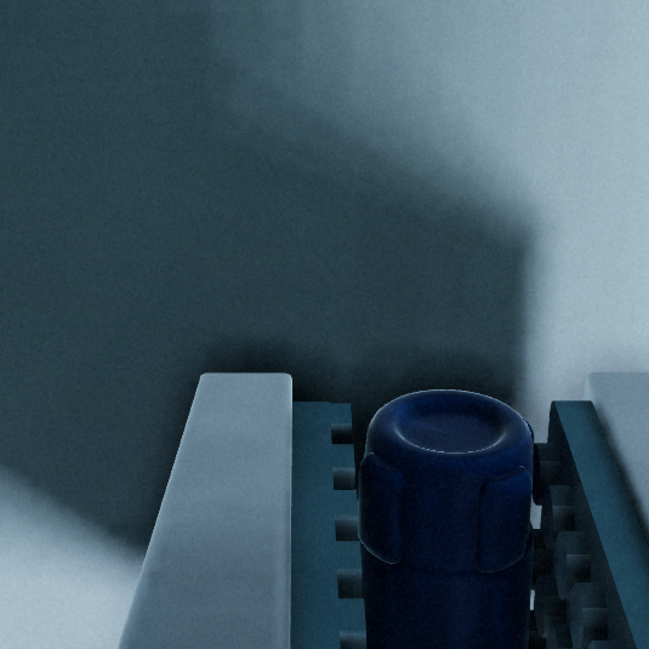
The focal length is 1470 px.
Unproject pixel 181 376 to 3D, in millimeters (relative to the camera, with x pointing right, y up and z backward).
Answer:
(-9, -3, -90)

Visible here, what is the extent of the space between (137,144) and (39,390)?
0.056 ft

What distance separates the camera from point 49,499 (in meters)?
0.093

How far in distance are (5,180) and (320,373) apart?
0.072 feet

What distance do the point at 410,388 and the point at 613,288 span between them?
14mm

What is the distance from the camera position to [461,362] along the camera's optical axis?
3.52 inches

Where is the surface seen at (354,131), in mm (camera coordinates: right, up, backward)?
(2, 11, -83)

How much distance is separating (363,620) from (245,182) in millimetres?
33

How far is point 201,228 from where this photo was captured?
0.281ft

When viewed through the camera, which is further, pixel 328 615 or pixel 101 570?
pixel 101 570

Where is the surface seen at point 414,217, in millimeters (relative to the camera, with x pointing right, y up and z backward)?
(5, 6, -86)

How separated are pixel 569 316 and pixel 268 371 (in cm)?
1.8

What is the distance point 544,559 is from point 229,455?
0.018 m

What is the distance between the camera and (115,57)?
8.1cm

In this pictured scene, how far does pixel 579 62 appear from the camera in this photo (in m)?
0.082

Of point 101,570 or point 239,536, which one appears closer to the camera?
point 239,536

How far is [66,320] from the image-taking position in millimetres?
88

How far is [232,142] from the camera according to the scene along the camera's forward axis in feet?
0.274

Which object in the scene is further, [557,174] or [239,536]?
[557,174]

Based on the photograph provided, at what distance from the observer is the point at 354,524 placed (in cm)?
6.6

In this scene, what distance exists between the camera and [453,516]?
70mm
